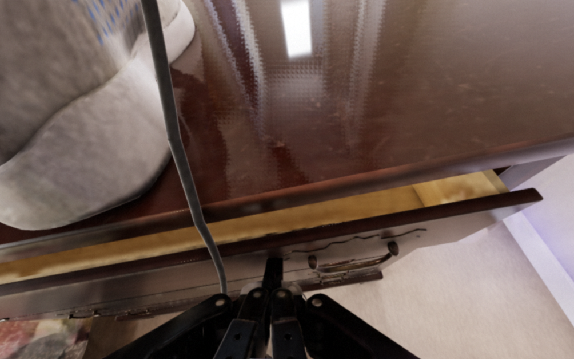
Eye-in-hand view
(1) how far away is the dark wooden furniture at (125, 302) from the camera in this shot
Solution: 439 millimeters.
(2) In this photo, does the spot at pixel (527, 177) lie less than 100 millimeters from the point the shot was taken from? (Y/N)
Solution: N.
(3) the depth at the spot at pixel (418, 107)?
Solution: 105 millimeters.
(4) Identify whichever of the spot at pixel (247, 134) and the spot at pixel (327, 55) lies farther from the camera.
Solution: The spot at pixel (327, 55).
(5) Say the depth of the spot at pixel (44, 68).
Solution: 73 millimeters.
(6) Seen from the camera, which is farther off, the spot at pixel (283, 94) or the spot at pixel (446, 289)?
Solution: The spot at pixel (446, 289).
